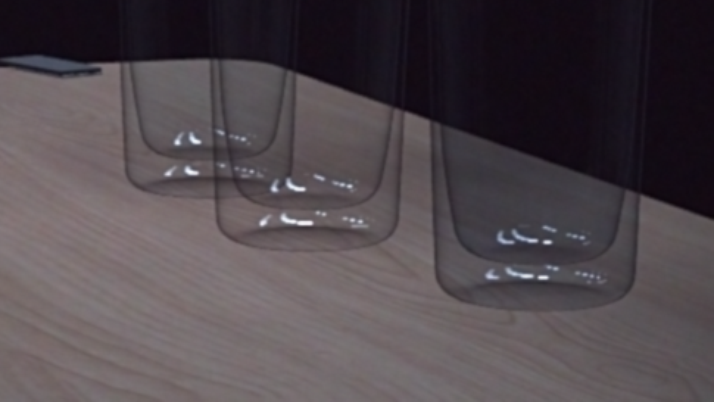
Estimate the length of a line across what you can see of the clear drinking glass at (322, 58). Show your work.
Physical span ~ 5.8 cm
Opposite edges: (209, 58), (406, 58)
Apparent span = 406 - 209 = 197 px
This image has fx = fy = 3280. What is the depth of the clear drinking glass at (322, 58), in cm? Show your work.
Depth = focal length * physical span / apparent span = 3280 * 5.8 / 197 = 96.6 cm
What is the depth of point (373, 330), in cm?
86.0
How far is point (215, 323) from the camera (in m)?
0.868
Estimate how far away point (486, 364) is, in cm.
82.0
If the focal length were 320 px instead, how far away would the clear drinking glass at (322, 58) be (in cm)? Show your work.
Depth = focal length * physical span / apparent span = 320 * 5.8 / 197 = 9.4 cm
